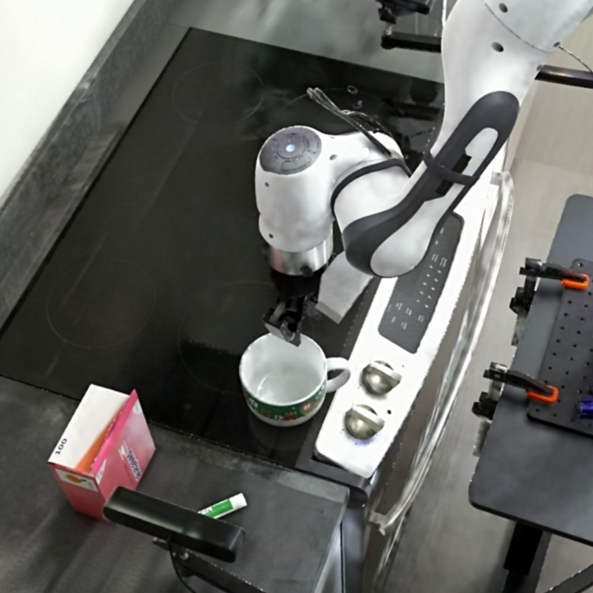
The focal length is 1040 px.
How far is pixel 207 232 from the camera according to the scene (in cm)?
170.1

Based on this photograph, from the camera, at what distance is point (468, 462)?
8.049 ft

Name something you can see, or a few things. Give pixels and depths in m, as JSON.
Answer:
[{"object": "sweetener box", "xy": [100, 424], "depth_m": 1.337}]

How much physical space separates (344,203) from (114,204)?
673mm

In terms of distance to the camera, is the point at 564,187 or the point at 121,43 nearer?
the point at 121,43

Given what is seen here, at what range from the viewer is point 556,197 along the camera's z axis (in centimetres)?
290.9

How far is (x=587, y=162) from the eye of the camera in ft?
9.77

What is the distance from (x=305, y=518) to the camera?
141.0 cm

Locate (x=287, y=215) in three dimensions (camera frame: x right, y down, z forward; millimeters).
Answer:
(-11, -91, 1186)

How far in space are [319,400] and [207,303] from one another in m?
0.28

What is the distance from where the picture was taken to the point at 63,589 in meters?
1.37

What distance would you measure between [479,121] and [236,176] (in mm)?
763

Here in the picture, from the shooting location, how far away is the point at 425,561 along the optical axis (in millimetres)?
2317

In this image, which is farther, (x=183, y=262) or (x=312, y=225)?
(x=183, y=262)

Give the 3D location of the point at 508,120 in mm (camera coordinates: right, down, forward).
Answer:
(217, -180, 1074)

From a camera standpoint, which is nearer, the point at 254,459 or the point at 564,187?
the point at 254,459

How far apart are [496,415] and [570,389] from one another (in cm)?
11.5

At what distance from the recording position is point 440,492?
241.2 cm
